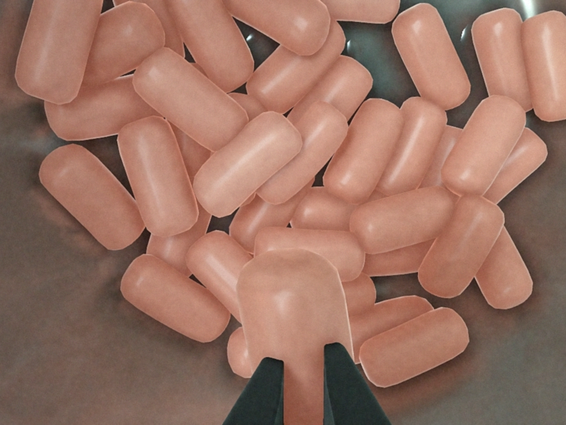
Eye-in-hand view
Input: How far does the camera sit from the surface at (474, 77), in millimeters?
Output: Somewhere near 254 millimeters.
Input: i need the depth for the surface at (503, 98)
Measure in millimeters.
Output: I'd say 231 millimeters.
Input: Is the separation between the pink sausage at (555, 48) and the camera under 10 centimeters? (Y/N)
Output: N
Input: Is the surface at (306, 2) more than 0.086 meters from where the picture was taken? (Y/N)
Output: Y
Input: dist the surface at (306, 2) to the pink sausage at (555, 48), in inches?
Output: They're about 3.6 inches apart.
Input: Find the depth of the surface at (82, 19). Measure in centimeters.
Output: 19.1 centimeters or so.
